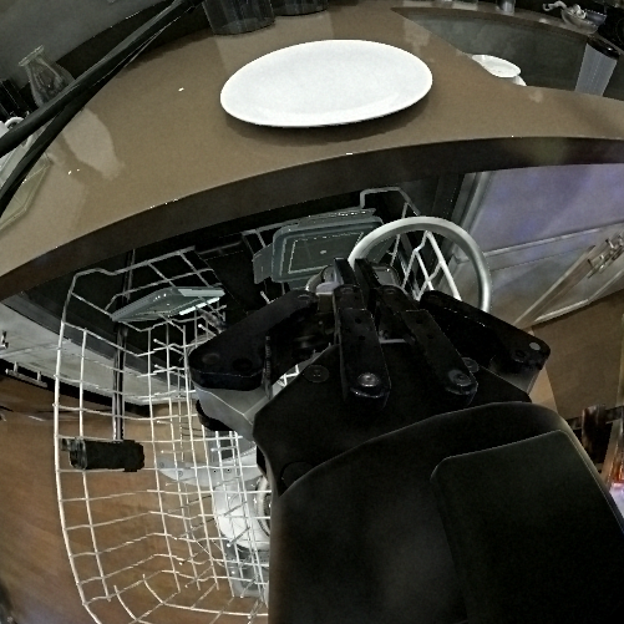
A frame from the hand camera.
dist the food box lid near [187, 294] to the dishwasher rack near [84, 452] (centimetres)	26.9
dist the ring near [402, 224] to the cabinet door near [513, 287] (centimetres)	50.3
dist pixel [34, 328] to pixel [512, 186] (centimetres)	68.8
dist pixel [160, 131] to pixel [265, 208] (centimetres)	16.1
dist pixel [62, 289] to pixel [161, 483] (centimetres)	91.1
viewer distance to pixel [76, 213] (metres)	0.227
